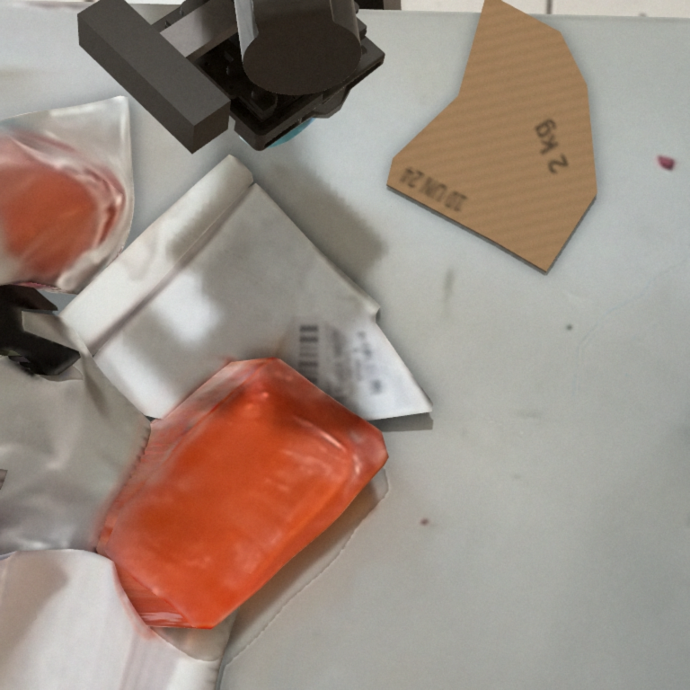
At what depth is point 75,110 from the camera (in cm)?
92.7

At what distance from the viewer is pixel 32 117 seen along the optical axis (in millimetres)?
915

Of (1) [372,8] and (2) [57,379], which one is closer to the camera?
(2) [57,379]

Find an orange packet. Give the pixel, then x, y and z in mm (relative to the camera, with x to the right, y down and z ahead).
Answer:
(237, 526), at (-67, 114, 837)

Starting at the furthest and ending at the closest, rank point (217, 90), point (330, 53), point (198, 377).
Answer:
point (198, 377)
point (217, 90)
point (330, 53)

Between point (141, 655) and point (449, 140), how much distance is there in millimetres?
404

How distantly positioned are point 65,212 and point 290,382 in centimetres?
18.7

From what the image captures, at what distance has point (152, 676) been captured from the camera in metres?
0.87

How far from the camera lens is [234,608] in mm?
845

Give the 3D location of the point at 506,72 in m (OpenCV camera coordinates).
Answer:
(0.112, -0.190, 0.929)

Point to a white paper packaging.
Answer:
(192, 308)

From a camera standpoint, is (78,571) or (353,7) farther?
(78,571)

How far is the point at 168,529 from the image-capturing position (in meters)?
0.84

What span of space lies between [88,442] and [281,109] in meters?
0.27

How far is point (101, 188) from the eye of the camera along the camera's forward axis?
34.81 inches

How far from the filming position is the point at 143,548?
0.84 meters

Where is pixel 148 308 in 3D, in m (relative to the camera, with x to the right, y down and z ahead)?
(-0.135, -0.025, 0.916)

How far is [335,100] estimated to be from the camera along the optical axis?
82.5cm

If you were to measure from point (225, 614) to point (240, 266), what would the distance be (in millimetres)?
237
